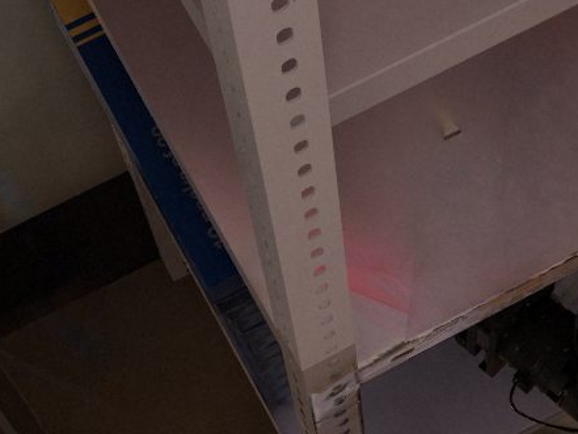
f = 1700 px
The shelf post seen at [300, 328] closer than 200cm to the lens?
[a] No [b] Yes
b
what depth is the spot at [193, 131] at
[a] 371.8cm [b] 65.1cm [c] 116.4cm [d] 208.0cm
c
Camera distance of the spot at [113, 29]?
[a] 120.0cm [b] 73.1cm
a
